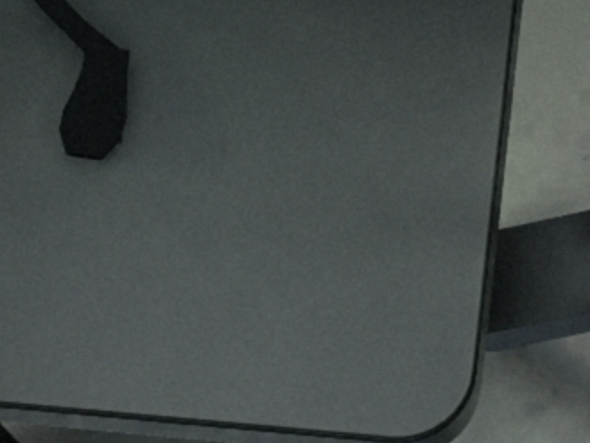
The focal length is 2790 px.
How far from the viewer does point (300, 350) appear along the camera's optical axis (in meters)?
0.642

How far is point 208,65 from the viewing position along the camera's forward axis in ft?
2.188

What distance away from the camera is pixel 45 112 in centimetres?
66.9

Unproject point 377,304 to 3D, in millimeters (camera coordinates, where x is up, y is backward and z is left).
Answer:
(-19, -643, -19)

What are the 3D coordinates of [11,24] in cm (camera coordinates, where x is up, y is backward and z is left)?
(4.8, -67.8, 6.9)

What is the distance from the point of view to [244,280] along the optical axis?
649mm

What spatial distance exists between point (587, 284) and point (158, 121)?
0.375ft

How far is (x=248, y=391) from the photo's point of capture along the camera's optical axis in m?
0.640

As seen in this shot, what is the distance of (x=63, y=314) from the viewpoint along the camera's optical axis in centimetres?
65.2

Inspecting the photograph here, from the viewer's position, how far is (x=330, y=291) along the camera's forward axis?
64.5 cm

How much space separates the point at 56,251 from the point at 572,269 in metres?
0.129

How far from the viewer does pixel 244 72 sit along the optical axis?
0.665 meters

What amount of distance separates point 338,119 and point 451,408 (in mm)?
75

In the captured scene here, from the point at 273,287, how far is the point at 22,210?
0.064 m

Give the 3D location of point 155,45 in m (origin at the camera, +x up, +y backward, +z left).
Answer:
(0.042, -0.671, 0.034)

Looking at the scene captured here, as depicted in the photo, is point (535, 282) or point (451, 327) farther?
point (535, 282)

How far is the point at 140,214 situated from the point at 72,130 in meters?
0.027

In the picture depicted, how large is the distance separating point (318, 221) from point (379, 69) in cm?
4.0

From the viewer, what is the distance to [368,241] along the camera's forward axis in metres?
0.648

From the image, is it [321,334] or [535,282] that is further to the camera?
[535,282]
